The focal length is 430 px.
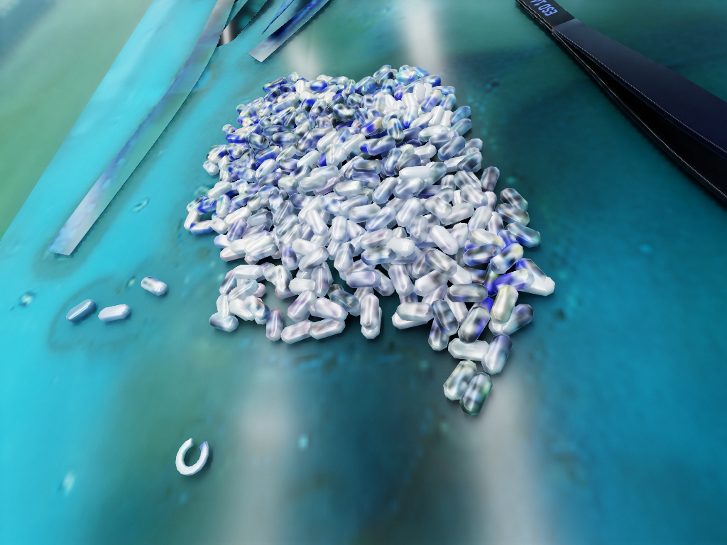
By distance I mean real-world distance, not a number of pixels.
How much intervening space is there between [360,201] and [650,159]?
0.210 feet

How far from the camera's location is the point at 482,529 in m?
0.064

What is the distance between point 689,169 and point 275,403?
0.095 meters

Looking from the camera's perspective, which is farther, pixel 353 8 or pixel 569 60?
pixel 353 8

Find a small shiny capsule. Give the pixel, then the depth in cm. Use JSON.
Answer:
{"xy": [471, 407], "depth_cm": 7.2}

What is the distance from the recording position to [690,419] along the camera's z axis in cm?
6.4

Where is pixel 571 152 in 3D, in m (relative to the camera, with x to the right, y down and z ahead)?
(0.049, -0.028, 0.100)

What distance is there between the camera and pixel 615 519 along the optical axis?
0.060m

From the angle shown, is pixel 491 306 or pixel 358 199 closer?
pixel 491 306

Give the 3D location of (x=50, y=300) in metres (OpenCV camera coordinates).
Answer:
(-0.094, 0.008, 0.129)

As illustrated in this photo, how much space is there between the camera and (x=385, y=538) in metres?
0.067

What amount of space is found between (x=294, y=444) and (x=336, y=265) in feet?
0.120

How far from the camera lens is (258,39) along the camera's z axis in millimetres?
194

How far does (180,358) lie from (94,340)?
31 millimetres

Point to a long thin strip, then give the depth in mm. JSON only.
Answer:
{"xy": [152, 133], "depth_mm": 168}

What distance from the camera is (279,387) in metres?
0.088

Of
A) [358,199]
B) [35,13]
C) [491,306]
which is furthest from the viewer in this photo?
[35,13]

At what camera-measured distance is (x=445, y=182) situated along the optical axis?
103 mm

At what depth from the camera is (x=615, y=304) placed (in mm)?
77

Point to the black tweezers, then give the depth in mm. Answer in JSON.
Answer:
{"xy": [696, 137], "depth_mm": 81}
